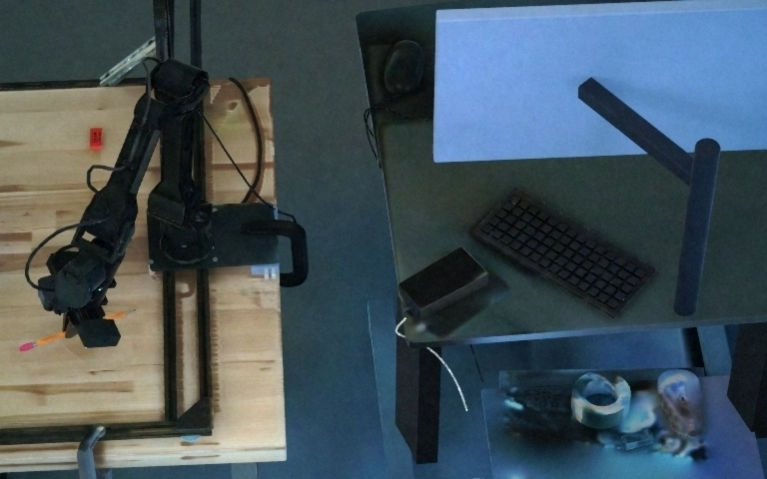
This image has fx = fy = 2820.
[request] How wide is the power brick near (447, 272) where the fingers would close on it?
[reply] 7 centimetres
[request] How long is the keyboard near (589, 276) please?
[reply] 28 centimetres
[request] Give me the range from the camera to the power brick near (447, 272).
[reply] 449 centimetres
